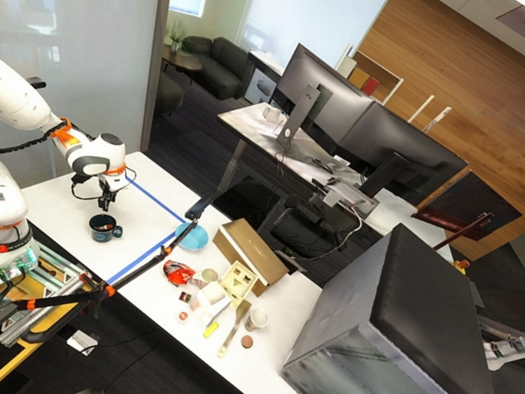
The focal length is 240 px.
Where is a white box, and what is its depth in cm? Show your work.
Location: (203, 310)
Edges: (198, 292), (219, 315)
Apparent span = sqrt((219 - 198)**2 + (315 - 292)**2) = 31 px
Physical span ~ 13.5 cm
Depth = focal length * physical span / apparent span = 240 * 13.5 / 31 = 104.5 cm
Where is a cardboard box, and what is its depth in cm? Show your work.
Location: (260, 257)
Edges: (225, 223), (273, 284)
Apparent span = sqrt((273 - 225)**2 + (284 - 223)**2) = 78 px
Physical span ~ 42.2 cm
Depth = focal length * physical span / apparent span = 240 * 42.2 / 78 = 129.8 cm
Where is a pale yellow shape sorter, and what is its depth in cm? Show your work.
Location: (231, 276)
Edges: (228, 272), (248, 288)
Apparent span = sqrt((248 - 228)**2 + (288 - 272)**2) = 26 px
Physical span ~ 12.0 cm
Depth = focal length * physical span / apparent span = 240 * 12.0 / 26 = 110.8 cm
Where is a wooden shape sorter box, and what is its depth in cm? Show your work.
Location: (234, 303)
Edges: (222, 275), (246, 294)
Apparent span = sqrt((246 - 222)**2 + (294 - 275)**2) = 31 px
Physical span ~ 14.0 cm
Depth = focal length * physical span / apparent span = 240 * 14.0 / 31 = 108.4 cm
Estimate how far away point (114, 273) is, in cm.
106.7
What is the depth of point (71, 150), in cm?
78.9
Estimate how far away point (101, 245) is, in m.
1.120
